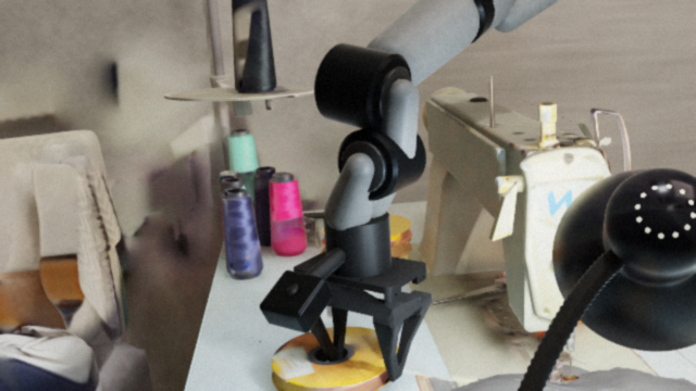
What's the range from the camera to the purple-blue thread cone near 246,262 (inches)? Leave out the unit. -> 36.9
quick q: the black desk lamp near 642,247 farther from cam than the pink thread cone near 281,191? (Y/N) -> N
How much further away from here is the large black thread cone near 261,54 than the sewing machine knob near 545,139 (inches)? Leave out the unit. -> 11.2
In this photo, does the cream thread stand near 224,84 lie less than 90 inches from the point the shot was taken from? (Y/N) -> Y
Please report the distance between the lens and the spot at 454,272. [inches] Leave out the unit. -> 36.0
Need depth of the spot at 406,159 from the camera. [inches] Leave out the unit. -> 22.7
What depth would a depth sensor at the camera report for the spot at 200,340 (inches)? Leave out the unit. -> 30.6
